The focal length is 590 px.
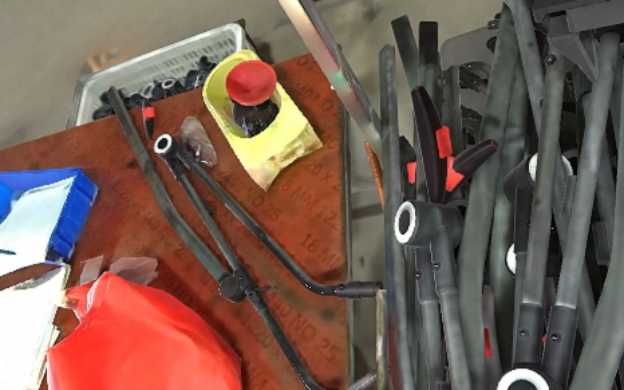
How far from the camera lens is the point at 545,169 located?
60.9 centimetres

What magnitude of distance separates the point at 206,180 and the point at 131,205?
223 mm

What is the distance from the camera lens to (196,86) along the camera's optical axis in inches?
76.41

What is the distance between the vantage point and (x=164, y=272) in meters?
1.166

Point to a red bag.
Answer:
(150, 345)

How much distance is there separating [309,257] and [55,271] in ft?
2.020

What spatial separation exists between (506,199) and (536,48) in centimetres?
17.0

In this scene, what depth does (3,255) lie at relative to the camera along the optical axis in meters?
1.294

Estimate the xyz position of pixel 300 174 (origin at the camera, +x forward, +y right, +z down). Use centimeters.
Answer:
(114.6, -2.3, -3.9)

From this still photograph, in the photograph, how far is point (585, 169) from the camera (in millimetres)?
579

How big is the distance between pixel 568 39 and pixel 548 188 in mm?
151

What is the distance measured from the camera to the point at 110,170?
4.517 feet

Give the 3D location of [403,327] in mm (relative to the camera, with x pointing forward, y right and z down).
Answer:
(704, 109, 158)

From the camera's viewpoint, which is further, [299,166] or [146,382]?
[299,166]

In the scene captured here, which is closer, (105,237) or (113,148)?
(105,237)

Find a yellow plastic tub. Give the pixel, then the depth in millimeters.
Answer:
[264,148], 1093 millimeters

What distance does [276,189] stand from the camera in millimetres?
1152

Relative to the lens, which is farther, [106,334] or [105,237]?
[105,237]

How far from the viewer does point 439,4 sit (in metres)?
2.025
